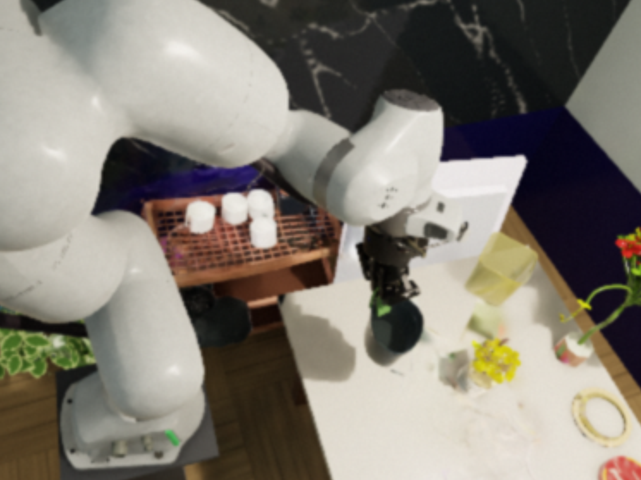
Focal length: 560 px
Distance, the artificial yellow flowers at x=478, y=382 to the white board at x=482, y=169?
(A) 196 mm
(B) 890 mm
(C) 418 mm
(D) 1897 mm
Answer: C
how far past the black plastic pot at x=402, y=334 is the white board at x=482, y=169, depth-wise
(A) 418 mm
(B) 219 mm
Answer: B
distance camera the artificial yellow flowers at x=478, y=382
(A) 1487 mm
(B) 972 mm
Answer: B
